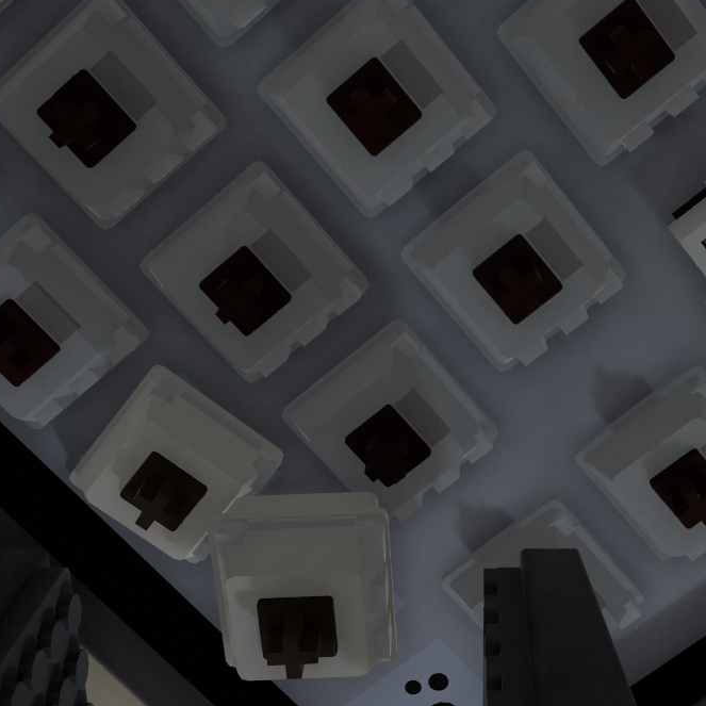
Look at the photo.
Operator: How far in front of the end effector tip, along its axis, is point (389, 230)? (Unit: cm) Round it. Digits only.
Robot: 2
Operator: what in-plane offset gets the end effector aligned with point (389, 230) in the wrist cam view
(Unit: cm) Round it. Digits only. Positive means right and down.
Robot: 1, -3
